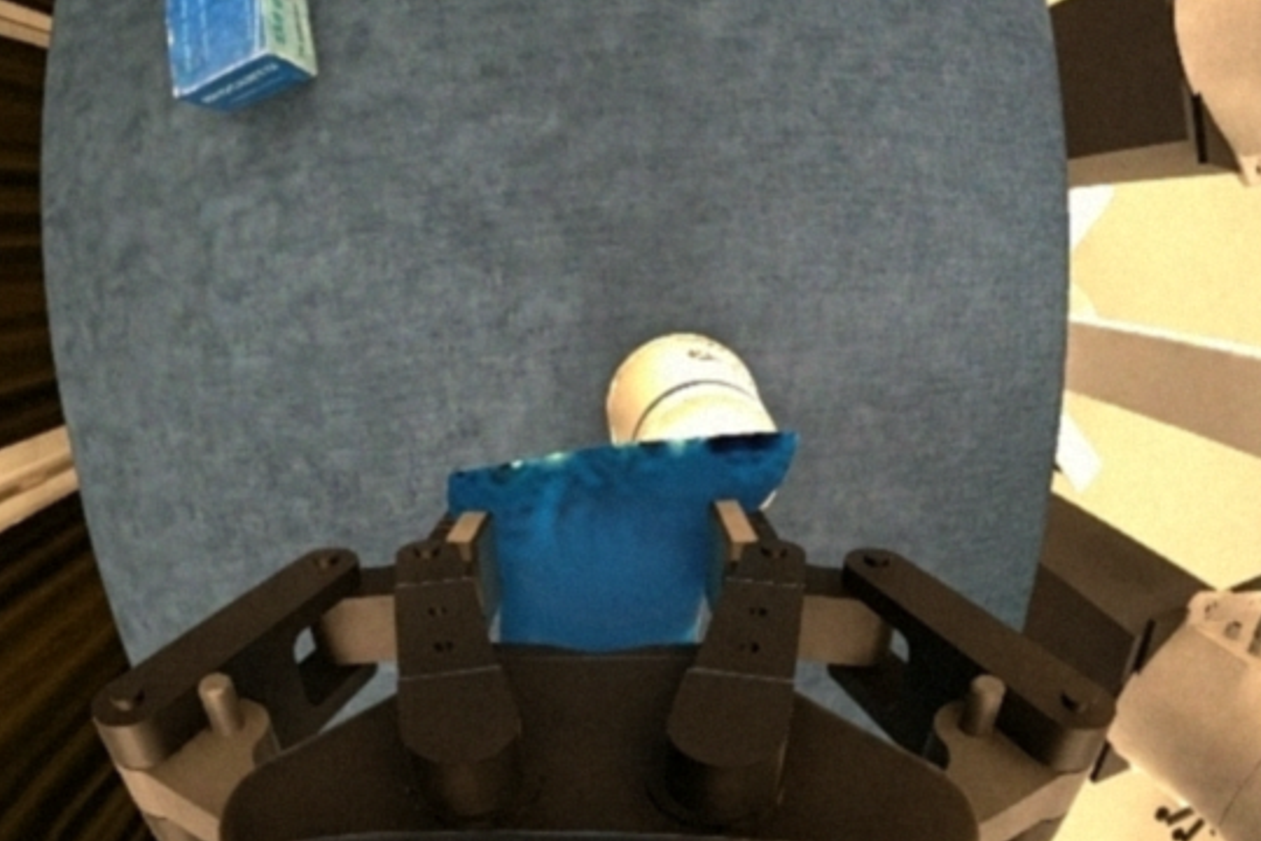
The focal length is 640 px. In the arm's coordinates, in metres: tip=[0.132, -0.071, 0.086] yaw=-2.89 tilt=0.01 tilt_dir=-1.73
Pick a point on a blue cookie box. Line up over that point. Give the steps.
Blue cookie box: at (239, 1)
Spot straight below the gripper: (607, 399)
Offset right in the image ≈ -0.168 m
Offset up in the image ≈ 0.195 m
Image right, in the arm's axes = (cos(yaw), sin(yaw)) = (cos(-2.89), sin(-2.89)) = (-0.969, -0.249)
Image up, in the arm's axes = (-sin(yaw), cos(yaw)) = (0.249, -0.969)
Move = offset right × image right + offset up × image up = -0.168 × (-0.969, -0.249) + 0.195 × (0.249, -0.969) = (0.211, -0.147) m
Target = tip + move = (0.132, -0.071) + (0.211, -0.147) = (0.343, -0.218) m
Length of the move = √(0.211² + (-0.147)²) = 0.257 m
Lined up already (within 0.02 m)? 0.257 ≥ 0.02, so no
